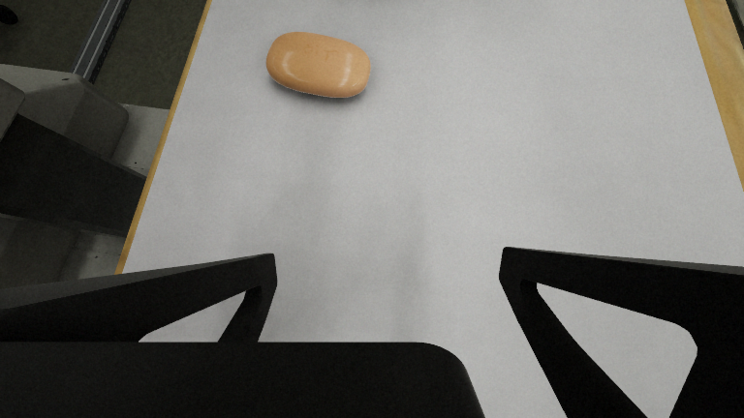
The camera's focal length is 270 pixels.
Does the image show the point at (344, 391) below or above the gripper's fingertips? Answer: In the image, the point at (344, 391) is below the gripper's fingertips.
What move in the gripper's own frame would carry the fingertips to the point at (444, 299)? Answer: Using the gripper's own axes, the move from the fingertips to the point at (444, 299) is 4.7 cm to the right, 6.9 cm down and 7.5 cm forward.
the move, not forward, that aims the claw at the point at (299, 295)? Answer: Go 5.9 cm to the left and 6.6 cm down.
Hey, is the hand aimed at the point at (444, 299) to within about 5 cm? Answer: No.
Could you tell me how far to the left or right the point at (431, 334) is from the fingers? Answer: 3.7 cm to the right.
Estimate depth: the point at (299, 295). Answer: Its depth is about 19.7 cm.
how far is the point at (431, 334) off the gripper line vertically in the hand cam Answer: Nudge it 8.9 cm down.
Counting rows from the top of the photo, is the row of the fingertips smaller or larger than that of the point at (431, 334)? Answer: The row number is smaller for the fingertips.
